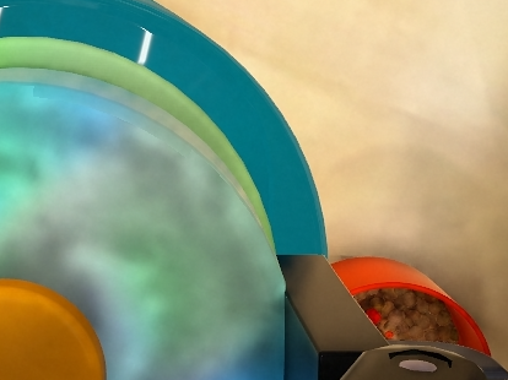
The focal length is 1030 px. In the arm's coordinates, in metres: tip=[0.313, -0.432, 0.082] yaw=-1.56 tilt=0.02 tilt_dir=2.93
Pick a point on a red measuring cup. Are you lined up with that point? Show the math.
Red measuring cup: at (381, 275)
Spot straight below the gripper: (60, 191)
Error right in the picture ~ 0.104 m
Error up in the picture ~ -0.063 m
Picture right, in the arm's axes = (cos(yaw), sin(yaw)) = (cos(-1.56), sin(-1.56)) = (0.011, -1.000)
Picture up, in the arm's axes = (-sin(yaw), cos(yaw)) = (1.000, 0.011)
Move = error right * picture right + error up * picture up = 0.104 * (0.011, -1.000) + (-0.063) * (1.000, 0.011) = (-0.062, -0.105) m
New position = tip + move = (0.313, -0.432) + (-0.062, -0.105) = (0.251, -0.537) m
Length of the move = sqrt((-0.062)**2 + (-0.105)**2) = 0.122 m
Lined up (within 0.02 m)? 0.122 >= 0.02, so no
